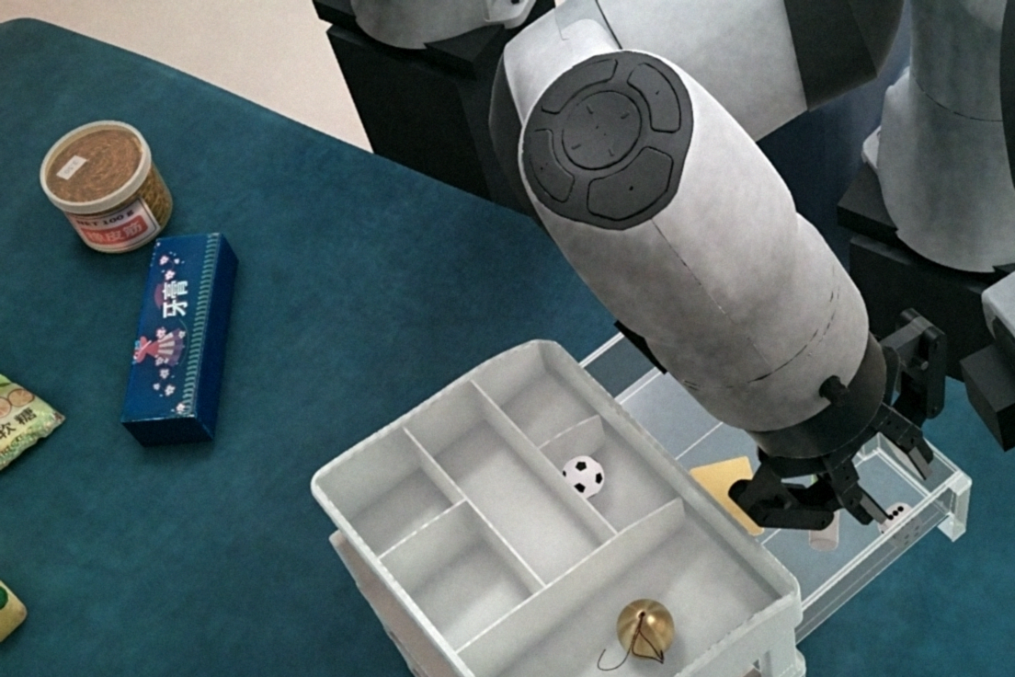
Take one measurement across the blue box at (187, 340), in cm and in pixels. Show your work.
Physical span ≈ 6.5 cm
Edges: (137, 333), (226, 346)
Span in the image = √((226 − 137)² + (346 − 333)²) = 90 px
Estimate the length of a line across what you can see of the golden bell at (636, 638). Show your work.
Physical span ≈ 2.7 cm
Edges: (616, 629), (665, 652)
Span in the image = √((665 − 616)² + (652 − 629)²) = 54 px
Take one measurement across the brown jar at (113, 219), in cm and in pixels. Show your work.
Physical span ≈ 7.7 cm
Edges: (81, 238), (168, 189)
Span in the image = √((168 − 81)² + (238 − 189)²) = 100 px
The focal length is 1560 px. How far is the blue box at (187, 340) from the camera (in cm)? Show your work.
Distance = focal length × physical span / span in the image = 1560 × 6.5 / 90 = 112.7 cm
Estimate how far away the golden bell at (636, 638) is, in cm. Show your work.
Distance = focal length × physical span / span in the image = 1560 × 2.7 / 54 = 78.0 cm
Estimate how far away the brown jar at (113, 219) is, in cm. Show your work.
Distance = focal length × physical span / span in the image = 1560 × 7.7 / 100 = 120.1 cm
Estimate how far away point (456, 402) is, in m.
0.842
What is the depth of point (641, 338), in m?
0.747
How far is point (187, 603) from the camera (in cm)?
105.4
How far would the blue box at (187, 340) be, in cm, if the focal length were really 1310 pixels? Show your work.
Distance = focal length × physical span / span in the image = 1310 × 6.5 / 90 = 94.6 cm
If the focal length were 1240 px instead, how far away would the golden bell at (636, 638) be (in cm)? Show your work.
Distance = focal length × physical span / span in the image = 1240 × 2.7 / 54 = 62.0 cm
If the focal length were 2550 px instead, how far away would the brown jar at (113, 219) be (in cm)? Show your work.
Distance = focal length × physical span / span in the image = 2550 × 7.7 / 100 = 196.3 cm
